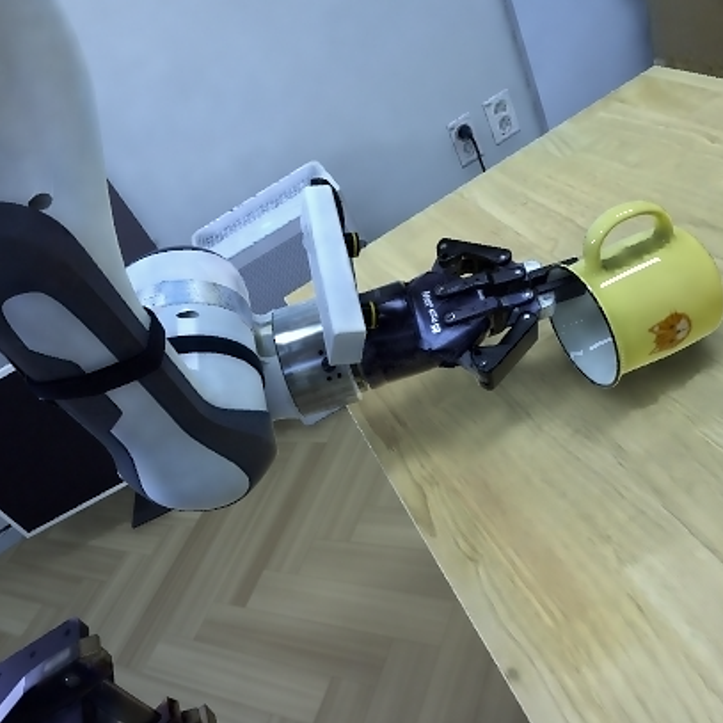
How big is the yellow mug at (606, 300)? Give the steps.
Actual span ≈ 11.8 cm
Edge pixels: (554, 329), (704, 247)
Span in pixels = √((704 - 554)² + (329 - 247)²) = 171 px
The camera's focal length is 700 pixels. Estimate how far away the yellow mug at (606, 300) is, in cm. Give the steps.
Depth = focal length × actual span / span in pixels = 700 × 11.8 / 171 = 48.3 cm
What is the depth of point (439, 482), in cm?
53.4
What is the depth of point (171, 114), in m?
1.61
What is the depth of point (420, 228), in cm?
81.5
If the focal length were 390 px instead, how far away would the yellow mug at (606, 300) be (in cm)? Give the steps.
Depth = focal length × actual span / span in pixels = 390 × 11.8 / 171 = 26.9 cm
